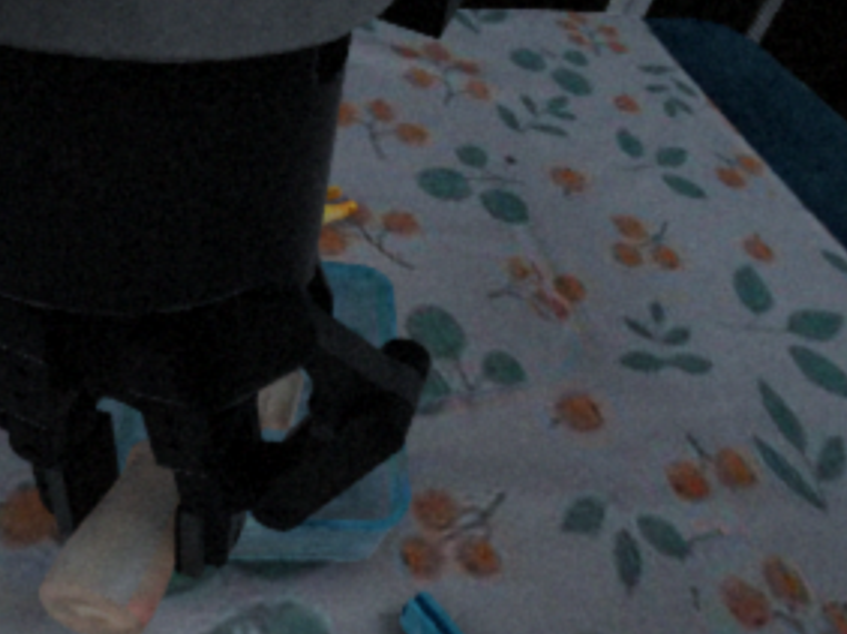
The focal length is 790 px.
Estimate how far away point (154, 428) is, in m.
0.172
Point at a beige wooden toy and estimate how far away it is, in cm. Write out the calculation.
Location: (136, 539)
Endpoints: (87, 519), (170, 575)
Apparent span = sqrt((170 - 87)^2 + (575 - 519)^2) = 100 px
Actual span: about 2.7 cm
Distance from the camera = focal length * actual span / apparent span = 790 * 2.7 / 100 = 21.3 cm
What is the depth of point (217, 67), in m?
0.101
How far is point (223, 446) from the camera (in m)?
0.188
